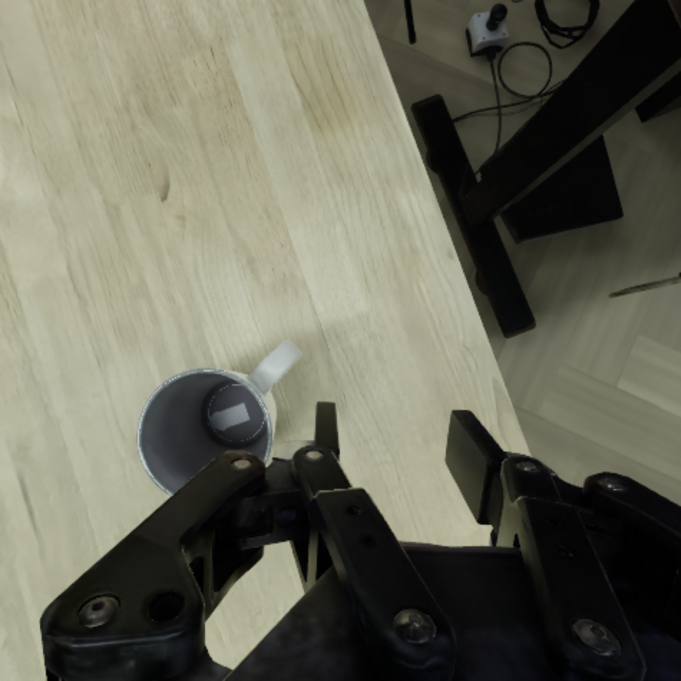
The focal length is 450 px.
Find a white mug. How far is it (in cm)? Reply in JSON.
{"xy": [178, 419], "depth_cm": 34.3}
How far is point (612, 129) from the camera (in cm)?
111.9
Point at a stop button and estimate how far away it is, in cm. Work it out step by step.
Pixel: (489, 43)
Opposite edges: (466, 35), (508, 30)
Size in the image = sqrt((508 - 466)^2 + (35 - 30)^2) = 42 px
True size: about 9.8 cm
Depth = focal length * true size / size in the image = 450 * 9.8 / 42 = 105.0 cm
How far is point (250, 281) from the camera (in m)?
0.413
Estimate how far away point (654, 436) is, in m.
1.081
